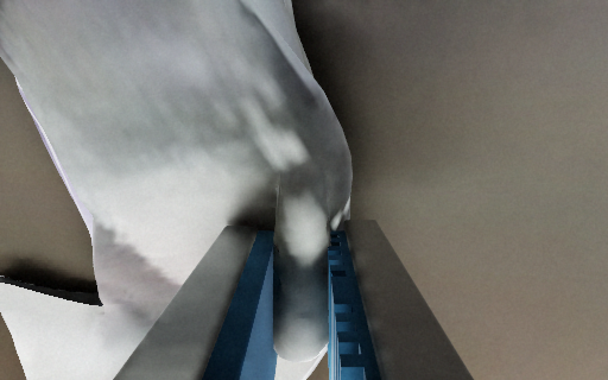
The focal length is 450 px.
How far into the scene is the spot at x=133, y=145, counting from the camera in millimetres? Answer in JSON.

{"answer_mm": 77}

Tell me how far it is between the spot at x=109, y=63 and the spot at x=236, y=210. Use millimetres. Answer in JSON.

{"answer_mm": 32}

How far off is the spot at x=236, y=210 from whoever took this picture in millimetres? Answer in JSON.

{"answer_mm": 77}

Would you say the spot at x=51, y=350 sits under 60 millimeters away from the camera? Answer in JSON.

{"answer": false}

